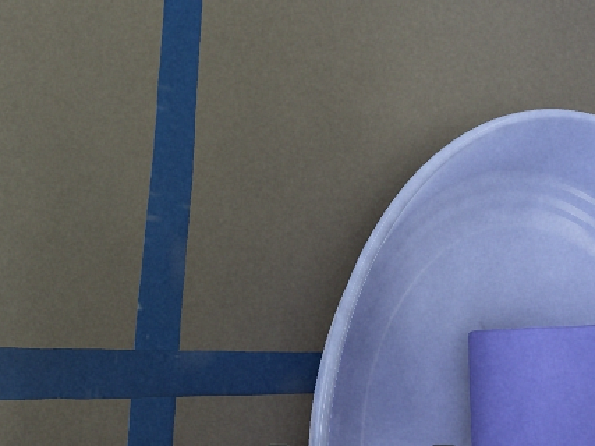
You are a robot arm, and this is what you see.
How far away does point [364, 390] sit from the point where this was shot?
about 0.159 m

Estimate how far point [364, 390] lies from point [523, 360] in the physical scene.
about 0.043 m

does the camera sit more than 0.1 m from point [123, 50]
yep

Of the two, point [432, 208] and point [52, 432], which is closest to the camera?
point [52, 432]

